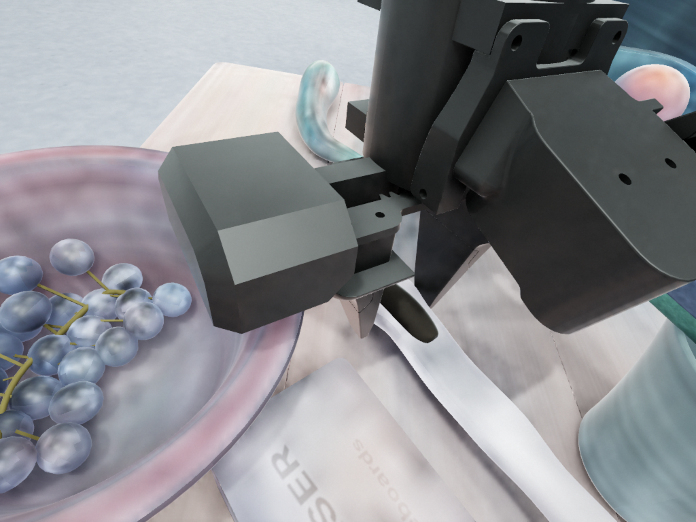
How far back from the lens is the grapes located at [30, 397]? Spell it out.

fourteen centimetres

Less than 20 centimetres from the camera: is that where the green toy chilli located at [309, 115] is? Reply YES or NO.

NO

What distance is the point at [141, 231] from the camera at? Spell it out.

eighteen centimetres

